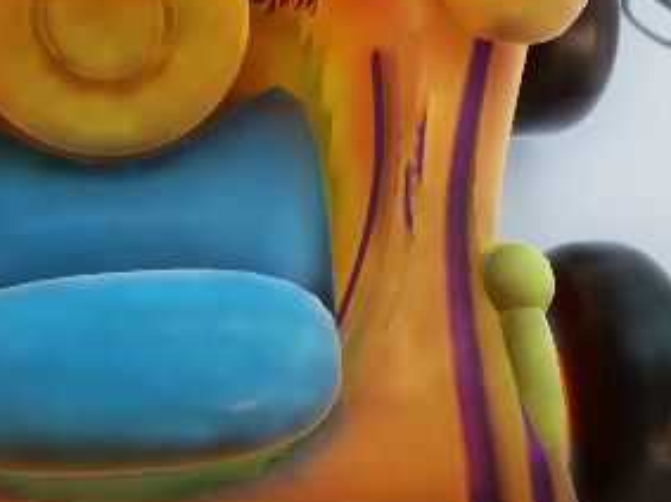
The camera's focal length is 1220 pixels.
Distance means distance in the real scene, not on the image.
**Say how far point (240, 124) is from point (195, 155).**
0.4 cm.

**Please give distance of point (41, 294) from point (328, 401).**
1.9 cm.

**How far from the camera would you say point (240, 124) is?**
9.4 cm.

